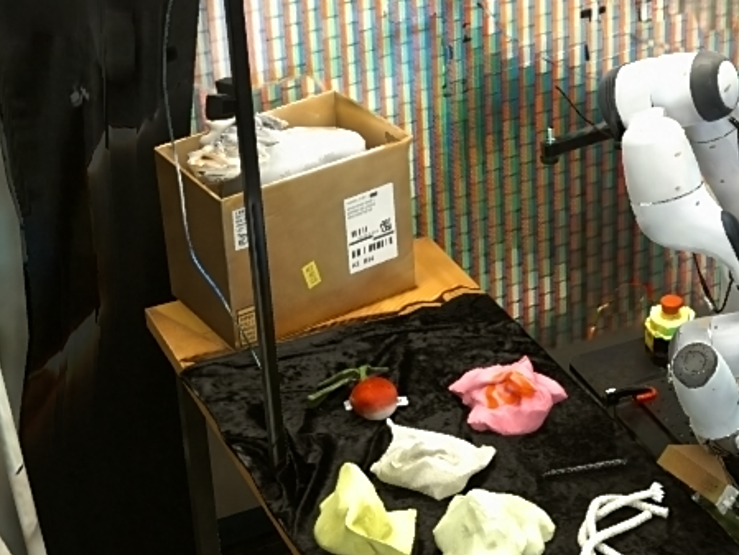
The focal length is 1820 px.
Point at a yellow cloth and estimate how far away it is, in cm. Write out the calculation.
Location: (357, 537)
Edge pixels: (322, 504), (414, 526)
Apparent size = sqrt((414 - 322)^2 + (526 - 504)^2) = 95 px
Actual size: about 14.6 cm
Depth = focal length * actual size / apparent size = 1820 * 14.6 / 95 = 279.7 cm
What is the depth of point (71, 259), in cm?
346.5
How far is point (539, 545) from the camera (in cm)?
270.6
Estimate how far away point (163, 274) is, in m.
3.610
